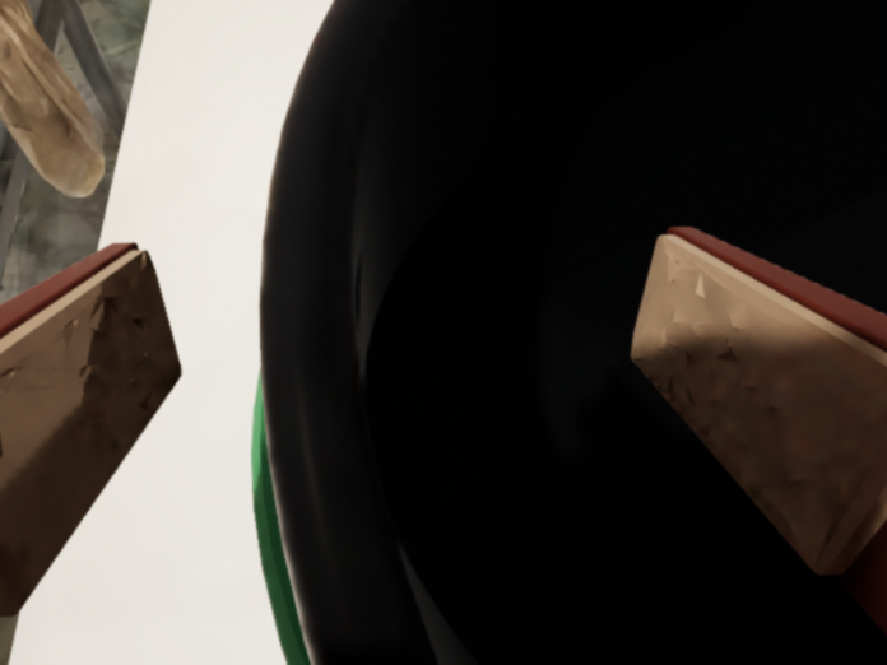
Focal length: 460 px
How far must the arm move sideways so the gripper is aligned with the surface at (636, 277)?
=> Right: 13.7 centimeters.
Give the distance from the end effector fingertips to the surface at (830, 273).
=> 21.2 centimeters.
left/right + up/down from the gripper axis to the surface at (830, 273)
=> Right: 18.1 centimeters, down: 4.1 centimeters.
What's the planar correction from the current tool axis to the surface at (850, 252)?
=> Right: 18.1 centimeters, down: 3.1 centimeters.
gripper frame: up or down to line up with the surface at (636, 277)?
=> Down.
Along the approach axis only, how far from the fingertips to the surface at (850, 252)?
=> 10.0 centimeters.
